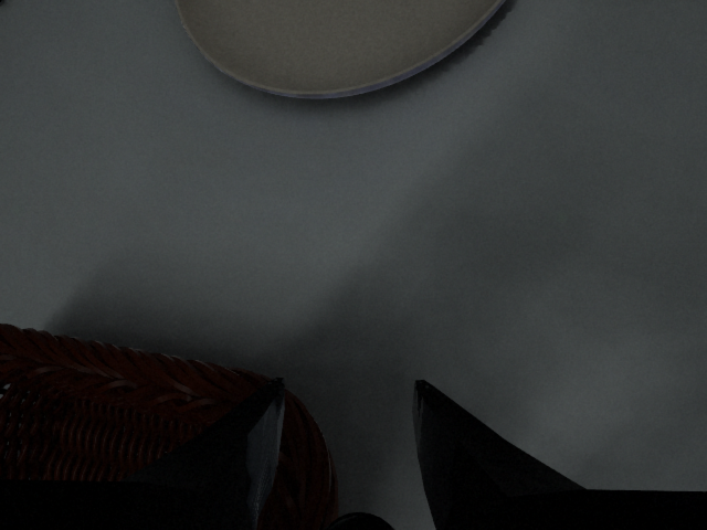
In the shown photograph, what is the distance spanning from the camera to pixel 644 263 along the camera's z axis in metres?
0.20

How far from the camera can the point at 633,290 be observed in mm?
204

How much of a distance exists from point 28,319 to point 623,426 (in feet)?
1.04

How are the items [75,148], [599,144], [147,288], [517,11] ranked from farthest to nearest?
[75,148]
[147,288]
[517,11]
[599,144]

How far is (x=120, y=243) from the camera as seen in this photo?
0.917 ft

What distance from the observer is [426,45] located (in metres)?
0.25

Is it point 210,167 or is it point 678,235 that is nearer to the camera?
point 678,235

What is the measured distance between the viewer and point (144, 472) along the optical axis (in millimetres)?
83

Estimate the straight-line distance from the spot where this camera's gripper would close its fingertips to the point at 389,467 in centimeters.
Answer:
9.7

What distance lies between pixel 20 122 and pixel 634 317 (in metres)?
0.38

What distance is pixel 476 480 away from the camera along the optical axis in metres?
0.09

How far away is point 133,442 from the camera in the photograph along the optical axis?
0.777 feet

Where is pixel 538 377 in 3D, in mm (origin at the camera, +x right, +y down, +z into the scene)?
(79, 48, 207)

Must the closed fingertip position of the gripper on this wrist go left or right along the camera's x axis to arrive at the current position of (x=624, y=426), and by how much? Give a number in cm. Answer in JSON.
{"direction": "right", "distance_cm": 11.0}

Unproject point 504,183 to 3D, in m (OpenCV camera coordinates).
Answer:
(0.071, -0.038, 0.228)

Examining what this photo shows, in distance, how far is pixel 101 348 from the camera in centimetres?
18.8

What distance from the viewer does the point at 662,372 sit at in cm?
19.5

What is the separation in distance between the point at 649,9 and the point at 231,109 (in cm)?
21.7

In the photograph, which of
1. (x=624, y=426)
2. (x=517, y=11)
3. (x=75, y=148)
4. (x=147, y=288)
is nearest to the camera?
(x=624, y=426)

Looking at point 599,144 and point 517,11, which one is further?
point 517,11

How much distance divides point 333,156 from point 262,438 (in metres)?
0.18

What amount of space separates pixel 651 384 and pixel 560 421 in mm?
38

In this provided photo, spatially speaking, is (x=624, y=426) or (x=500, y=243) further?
(x=500, y=243)

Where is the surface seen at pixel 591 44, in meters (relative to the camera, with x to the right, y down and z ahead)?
(0.114, -0.105, 0.231)

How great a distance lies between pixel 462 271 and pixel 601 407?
3.16 inches

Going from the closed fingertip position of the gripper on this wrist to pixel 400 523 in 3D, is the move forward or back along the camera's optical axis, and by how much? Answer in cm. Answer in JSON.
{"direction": "forward", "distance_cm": 7.4}

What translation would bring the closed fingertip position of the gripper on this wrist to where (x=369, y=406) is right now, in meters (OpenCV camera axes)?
(0.008, 0.028, 0.087)
